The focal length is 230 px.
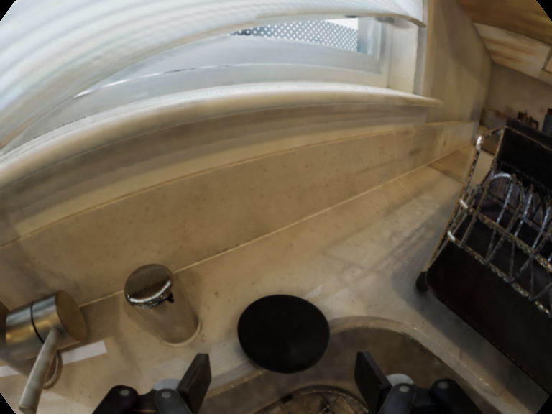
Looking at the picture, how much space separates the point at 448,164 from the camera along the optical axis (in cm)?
50.1

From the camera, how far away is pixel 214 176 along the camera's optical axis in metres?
0.202

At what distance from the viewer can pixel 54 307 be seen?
0.316 ft

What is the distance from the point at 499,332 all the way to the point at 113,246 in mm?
333

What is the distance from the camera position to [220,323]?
0.601 ft

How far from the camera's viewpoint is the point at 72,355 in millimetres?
125

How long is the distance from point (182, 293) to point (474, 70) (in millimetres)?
1126

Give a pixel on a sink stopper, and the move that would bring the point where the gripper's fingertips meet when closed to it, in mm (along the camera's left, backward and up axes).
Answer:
(304, 341), offset (-17, -27, -5)

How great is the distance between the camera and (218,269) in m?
0.236

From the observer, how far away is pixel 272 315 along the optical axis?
0.547ft

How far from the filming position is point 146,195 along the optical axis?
0.173m

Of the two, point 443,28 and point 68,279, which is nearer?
point 68,279

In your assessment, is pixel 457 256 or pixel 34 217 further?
pixel 457 256

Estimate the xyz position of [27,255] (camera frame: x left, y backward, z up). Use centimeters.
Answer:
(22.9, -11.8, -4.5)

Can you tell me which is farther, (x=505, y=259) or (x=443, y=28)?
(x=443, y=28)

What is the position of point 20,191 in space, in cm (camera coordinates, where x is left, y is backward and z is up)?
(20.9, -10.2, 1.3)

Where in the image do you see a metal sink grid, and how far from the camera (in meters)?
(283,401), 0.264 meters

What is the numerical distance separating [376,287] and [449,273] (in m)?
0.080

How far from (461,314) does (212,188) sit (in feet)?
0.772
